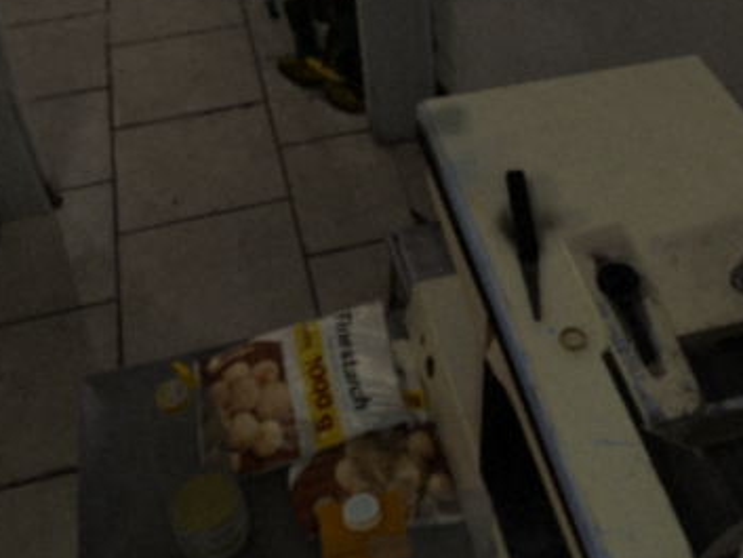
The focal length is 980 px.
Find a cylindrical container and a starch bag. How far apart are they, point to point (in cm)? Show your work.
Cylindrical container: pixel (205, 531), depth: about 100.2 cm
Starch bag: pixel (274, 394), depth: about 114.2 cm
Gap across the image: about 11.4 cm
Depth gap = 114.2 - 100.2 = 14.0 cm
Total distance = sqrt(gap across the image^2 + depth gap^2) = sqrt(11.4^2 + 14.0^2) = 18.1 cm
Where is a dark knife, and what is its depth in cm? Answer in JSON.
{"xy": [525, 255], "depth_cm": 87.0}
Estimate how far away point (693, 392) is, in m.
0.753
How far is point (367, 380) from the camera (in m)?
1.141
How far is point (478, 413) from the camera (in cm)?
100.7
